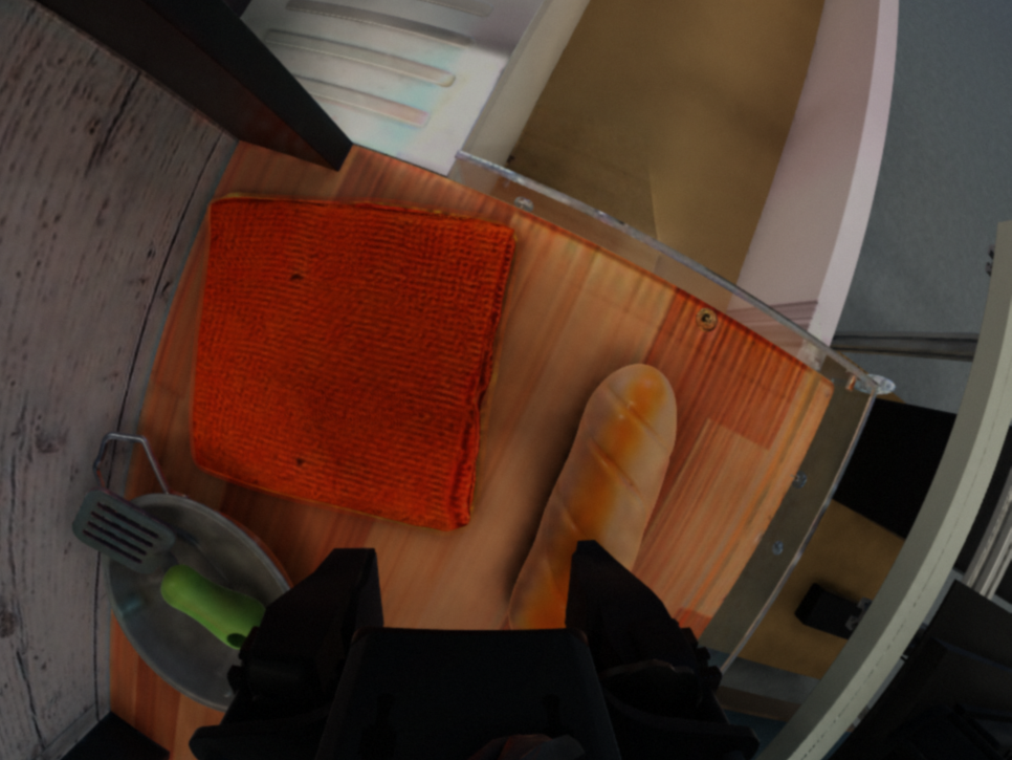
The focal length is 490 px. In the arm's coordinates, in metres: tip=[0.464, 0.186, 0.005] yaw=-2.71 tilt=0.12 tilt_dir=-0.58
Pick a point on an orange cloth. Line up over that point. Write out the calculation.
Orange cloth: pixel (337, 407)
Where the gripper would land: (482, 527)
Offset right in the image ~ -0.048 m
Offset up in the image ~ 0.043 m
Image right, in the arm's axes = (cos(yaw), sin(yaw)) = (cos(-2.71), sin(-2.71)) = (-0.908, -0.418)
Image up, in the arm's axes = (-sin(yaw), cos(yaw)) = (0.418, -0.908)
Move = offset right * image right + offset up * image up = -0.048 * (-0.908, -0.418) + 0.043 * (0.418, -0.908) = (0.062, -0.019) m
Target = tip + move = (0.464, 0.186) + (0.062, -0.019) = (0.526, 0.167) m
Length of the move = sqrt(0.062**2 + (-0.019)**2) = 0.065 m
Lined up to begin with (within 0.02 m)? 0.065 >= 0.02, so no
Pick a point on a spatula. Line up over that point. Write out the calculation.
Spatula: pixel (180, 591)
Where the gripper would land: (482, 527)
Offset right in the image ~ -0.108 m
Offset up in the image ~ -0.022 m
Image right, in the arm's axes = (cos(yaw), sin(yaw)) = (cos(-2.71), sin(-2.71)) = (-0.908, -0.418)
Image up, in the arm's axes = (-sin(yaw), cos(yaw)) = (0.418, -0.908)
Move = offset right * image right + offset up * image up = -0.108 * (-0.908, -0.418) + (-0.022) * (0.418, -0.908) = (0.089, 0.065) m
Target = tip + move = (0.464, 0.186) + (0.089, 0.065) = (0.553, 0.251) m
Length of the move = sqrt(0.089**2 + 0.065**2) = 0.110 m
Lined up to begin with (within 0.02 m)? 0.110 >= 0.02, so no
